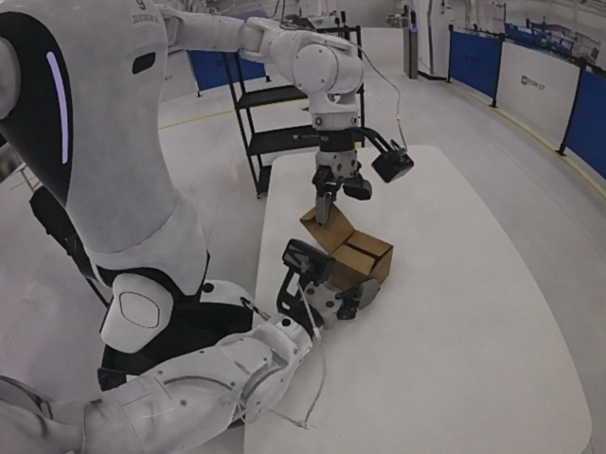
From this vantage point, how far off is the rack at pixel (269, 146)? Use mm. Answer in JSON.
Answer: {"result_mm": 1819}
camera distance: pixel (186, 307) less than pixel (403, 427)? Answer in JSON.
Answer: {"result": false}
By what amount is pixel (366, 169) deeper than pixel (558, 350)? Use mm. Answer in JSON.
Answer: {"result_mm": 488}
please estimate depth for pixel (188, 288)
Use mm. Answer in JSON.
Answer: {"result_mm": 505}
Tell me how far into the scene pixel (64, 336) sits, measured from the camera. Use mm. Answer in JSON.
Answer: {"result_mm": 1198}
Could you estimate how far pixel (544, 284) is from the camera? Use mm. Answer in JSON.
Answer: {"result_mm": 1092}
